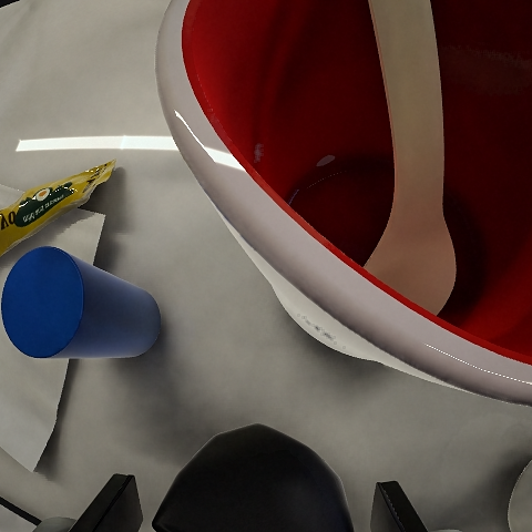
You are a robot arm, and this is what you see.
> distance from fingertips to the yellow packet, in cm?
14.8 cm
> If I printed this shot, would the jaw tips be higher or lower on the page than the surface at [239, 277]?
lower
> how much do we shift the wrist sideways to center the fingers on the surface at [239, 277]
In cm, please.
0.7 cm to the left
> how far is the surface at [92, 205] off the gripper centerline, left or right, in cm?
7.9 cm to the left
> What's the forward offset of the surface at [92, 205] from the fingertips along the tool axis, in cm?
4.1 cm
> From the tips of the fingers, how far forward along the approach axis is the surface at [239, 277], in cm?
3.3 cm
